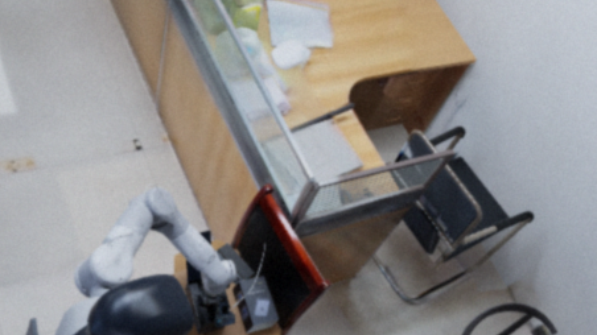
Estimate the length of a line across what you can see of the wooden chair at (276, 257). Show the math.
Physical size ≈ 45.0 cm
Edges: (249, 203), (306, 315)
Size in pixels = sqrt((306 - 249)^2 + (315 - 203)^2) = 126 px
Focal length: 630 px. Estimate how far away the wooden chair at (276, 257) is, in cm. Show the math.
Distance = focal length * physical size / size in pixels = 630 * 45.0 / 126 = 225.0 cm
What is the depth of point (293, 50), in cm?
275.0
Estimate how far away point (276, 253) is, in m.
2.23
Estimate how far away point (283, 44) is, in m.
2.75
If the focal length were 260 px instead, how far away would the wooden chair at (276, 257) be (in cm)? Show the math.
Distance = focal length * physical size / size in pixels = 260 * 45.0 / 126 = 92.9 cm
